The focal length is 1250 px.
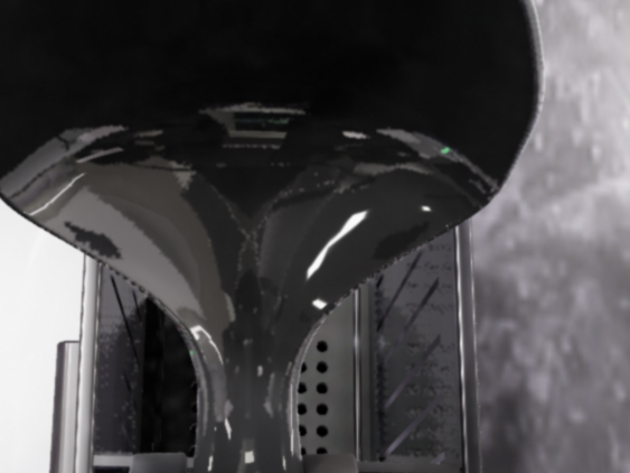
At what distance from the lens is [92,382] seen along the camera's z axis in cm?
18.9

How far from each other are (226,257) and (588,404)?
0.18 m

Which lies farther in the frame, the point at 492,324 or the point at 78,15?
the point at 492,324

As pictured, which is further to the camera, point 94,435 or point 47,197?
point 94,435

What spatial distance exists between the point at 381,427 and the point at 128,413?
0.06m

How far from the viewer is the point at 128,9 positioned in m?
0.12

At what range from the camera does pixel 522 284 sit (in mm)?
317

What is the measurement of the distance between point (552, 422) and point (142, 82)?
0.20 meters

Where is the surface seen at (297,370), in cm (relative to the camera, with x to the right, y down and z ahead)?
(-0.2, 1.6, 14.7)

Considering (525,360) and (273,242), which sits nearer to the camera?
(273,242)

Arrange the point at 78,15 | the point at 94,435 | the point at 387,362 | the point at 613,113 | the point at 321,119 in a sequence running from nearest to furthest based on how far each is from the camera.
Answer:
the point at 78,15
the point at 321,119
the point at 94,435
the point at 387,362
the point at 613,113

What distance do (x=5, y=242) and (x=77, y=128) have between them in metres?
0.19

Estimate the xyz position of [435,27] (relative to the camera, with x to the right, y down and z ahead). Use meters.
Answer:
(0.011, -0.020, 0.120)

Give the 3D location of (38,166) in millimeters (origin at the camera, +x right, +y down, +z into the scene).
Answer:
(-30, -8, 135)

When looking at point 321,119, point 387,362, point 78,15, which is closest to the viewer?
point 78,15

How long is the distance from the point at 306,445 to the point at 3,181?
0.557ft

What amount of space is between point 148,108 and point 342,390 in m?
0.17

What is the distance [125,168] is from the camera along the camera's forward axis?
0.462 feet

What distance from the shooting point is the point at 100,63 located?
0.423 ft

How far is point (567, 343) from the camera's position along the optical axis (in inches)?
12.30

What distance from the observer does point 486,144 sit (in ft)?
0.43

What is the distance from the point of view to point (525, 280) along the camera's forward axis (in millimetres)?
317

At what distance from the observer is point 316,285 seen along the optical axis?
5.69 inches
